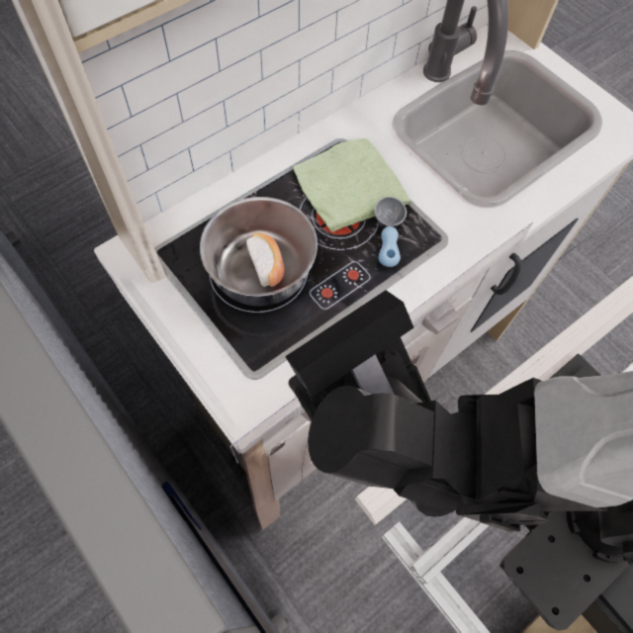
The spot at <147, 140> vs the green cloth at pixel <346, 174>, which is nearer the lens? The spot at <147, 140>.
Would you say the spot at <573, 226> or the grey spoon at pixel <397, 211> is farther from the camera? The spot at <573, 226>.
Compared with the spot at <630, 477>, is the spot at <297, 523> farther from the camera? Yes.
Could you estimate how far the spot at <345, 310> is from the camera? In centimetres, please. 64.5 centimetres.
